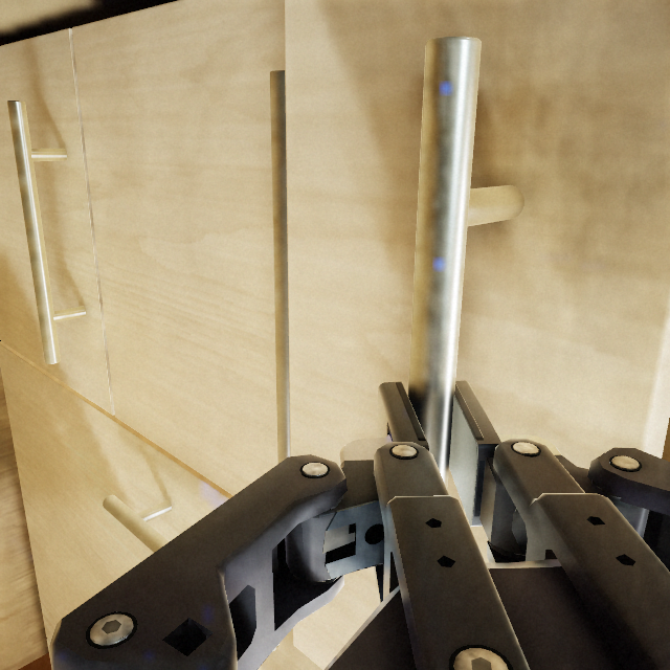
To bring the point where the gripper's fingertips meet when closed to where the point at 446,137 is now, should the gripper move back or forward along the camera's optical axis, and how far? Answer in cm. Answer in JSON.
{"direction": "back", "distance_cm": 3.6}

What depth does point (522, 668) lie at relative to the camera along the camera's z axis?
68mm

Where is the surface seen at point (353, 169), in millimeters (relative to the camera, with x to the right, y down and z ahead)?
(6, -55, 202)

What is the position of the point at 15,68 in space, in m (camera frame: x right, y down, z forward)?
(-0.269, -0.224, 0.517)

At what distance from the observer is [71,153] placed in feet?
1.559

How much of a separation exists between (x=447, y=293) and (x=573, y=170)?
0.045m

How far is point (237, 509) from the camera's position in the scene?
0.105 metres

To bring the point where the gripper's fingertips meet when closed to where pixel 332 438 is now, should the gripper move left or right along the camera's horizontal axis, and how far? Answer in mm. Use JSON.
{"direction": "left", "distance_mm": 26}

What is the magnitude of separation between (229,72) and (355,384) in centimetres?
19.4

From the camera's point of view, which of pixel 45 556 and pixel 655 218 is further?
pixel 45 556

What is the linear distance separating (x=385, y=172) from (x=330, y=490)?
0.114 metres

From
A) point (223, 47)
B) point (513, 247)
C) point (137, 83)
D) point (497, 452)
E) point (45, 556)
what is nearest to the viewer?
point (497, 452)

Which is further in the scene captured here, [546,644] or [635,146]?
[635,146]

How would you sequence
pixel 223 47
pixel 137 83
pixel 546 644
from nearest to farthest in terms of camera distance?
pixel 546 644 < pixel 223 47 < pixel 137 83

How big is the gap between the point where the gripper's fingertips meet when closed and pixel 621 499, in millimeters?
62

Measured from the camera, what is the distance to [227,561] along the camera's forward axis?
0.093 m

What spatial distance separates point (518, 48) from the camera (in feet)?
0.508

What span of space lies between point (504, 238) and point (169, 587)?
0.409ft

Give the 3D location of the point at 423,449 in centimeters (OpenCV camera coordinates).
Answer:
(1.8, 2.3, 12.5)

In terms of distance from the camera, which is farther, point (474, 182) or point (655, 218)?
point (474, 182)

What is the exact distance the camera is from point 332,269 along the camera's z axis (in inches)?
8.63

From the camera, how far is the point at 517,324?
17.2 centimetres

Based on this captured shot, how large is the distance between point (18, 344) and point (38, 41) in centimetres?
32.9

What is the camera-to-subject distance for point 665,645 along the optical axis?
0.071 m

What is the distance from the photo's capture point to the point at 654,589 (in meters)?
0.080

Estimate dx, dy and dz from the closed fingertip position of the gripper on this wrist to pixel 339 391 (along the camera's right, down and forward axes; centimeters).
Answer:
(-2.3, -0.1, 6.0)

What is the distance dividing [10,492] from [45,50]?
0.647 meters
